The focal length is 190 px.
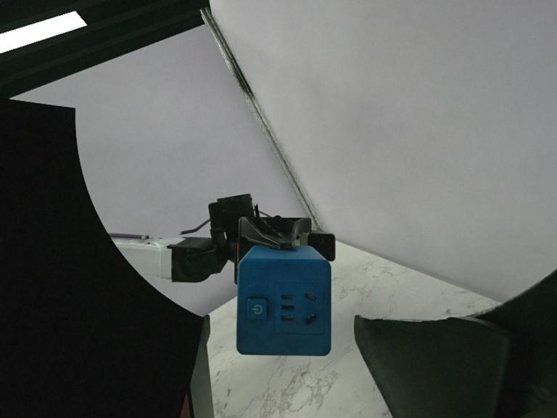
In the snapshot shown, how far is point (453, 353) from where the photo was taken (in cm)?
4.9

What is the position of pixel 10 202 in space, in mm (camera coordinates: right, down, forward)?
(-18, 0, 13)

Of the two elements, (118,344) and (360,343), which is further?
(360,343)

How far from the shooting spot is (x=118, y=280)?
0.01m

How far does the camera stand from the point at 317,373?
271 mm

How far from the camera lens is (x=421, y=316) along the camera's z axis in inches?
10.67

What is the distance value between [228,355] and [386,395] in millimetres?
426

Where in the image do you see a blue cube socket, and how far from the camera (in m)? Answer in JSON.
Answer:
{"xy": [299, 324], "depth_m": 0.116}

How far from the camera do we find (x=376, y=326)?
0.09 m

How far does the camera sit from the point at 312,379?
26.5 centimetres

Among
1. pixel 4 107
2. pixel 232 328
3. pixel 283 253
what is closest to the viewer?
pixel 4 107

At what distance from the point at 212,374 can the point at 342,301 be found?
0.30 meters

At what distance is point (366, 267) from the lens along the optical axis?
1.438 feet

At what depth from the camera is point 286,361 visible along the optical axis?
1.033 ft

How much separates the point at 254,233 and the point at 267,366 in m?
0.28

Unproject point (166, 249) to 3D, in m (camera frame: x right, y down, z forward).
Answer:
(-0.172, 0.062, 0.288)

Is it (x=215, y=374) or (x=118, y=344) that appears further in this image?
(x=215, y=374)

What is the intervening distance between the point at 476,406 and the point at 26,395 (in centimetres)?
7.7
